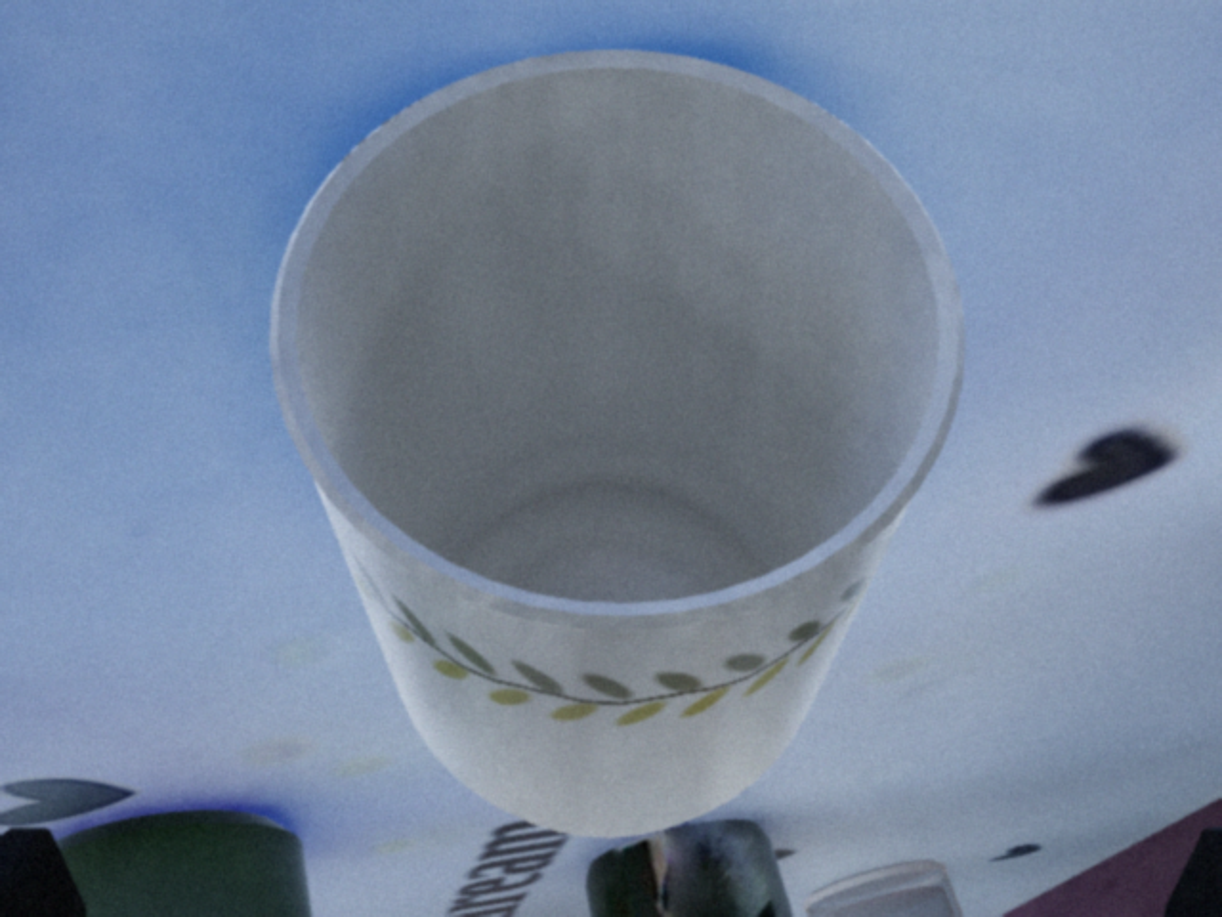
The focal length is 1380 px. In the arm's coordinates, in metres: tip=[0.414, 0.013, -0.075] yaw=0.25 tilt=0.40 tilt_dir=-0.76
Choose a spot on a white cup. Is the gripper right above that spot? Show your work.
White cup: at (705, 373)
Spot straight below the gripper: (581, 671)
Error right in the image: about 0.027 m
Error up in the image: about -0.040 m, ignoring height (the point only appears above the landing spot because of the viewpoint)
Image right, in the arm's axes = (cos(yaw), sin(yaw)) = (cos(0.25), sin(0.25)) = (0.969, 0.247)
Image up, in the arm's axes = (-sin(yaw), cos(yaw)) = (-0.247, 0.969)
Move = error right * image right + error up * image up = 0.027 * (0.969, 0.247) + (-0.040) * (-0.247, 0.969) = (0.036, -0.032) m
Target = tip + move = (0.414, 0.013) + (0.036, -0.032) = (0.450, -0.019) m
Distance to move = sqrt(0.036^2 + (-0.032)^2) = 0.048 m
Lined up (within 0.02 m)? 0.048 >= 0.02, so no
